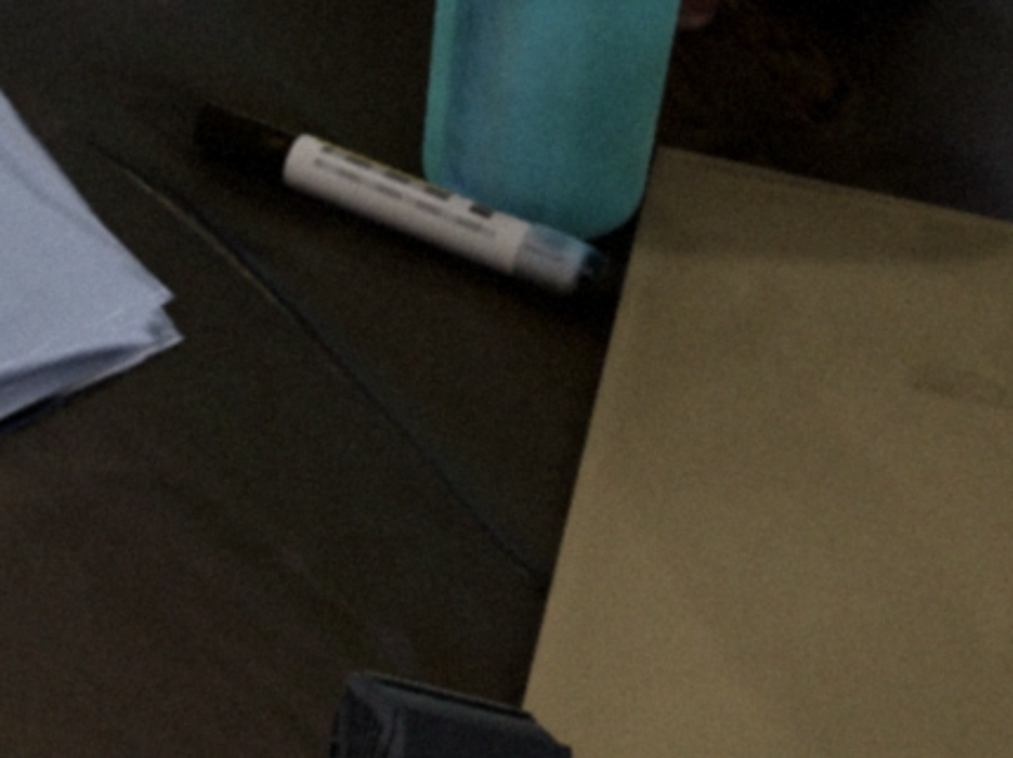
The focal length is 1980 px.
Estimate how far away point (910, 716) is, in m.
0.499
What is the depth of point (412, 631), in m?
0.492
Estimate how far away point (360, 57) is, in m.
0.652
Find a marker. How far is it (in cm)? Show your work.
Location: (376, 197)
Opposite edges: (196, 120), (516, 248)
Size in pixels = sqrt((516 - 196)**2 + (248 - 120)**2) = 345 px
Physical size ~ 10.7 cm
Depth = focal length * physical size / size in pixels = 1980 * 10.7 / 345 = 61.4 cm
